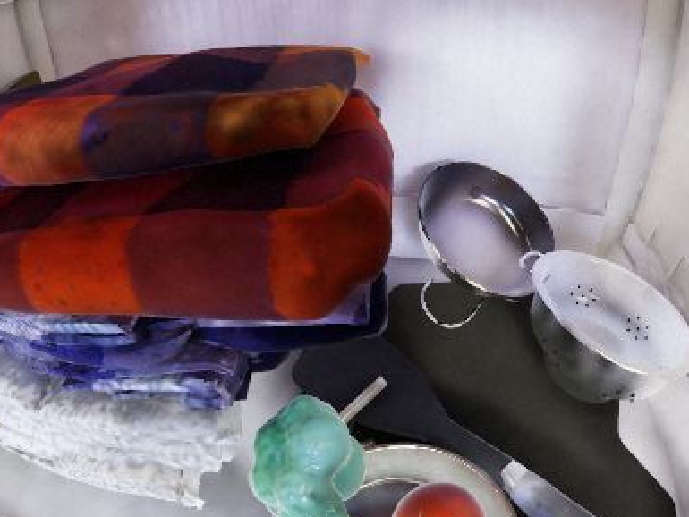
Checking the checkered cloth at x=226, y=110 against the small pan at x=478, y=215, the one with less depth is the checkered cloth.
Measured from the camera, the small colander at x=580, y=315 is 8.6 inches away.
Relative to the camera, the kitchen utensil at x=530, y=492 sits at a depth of 5.3 inches.
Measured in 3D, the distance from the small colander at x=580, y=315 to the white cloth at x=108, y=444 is 10.0 inches.
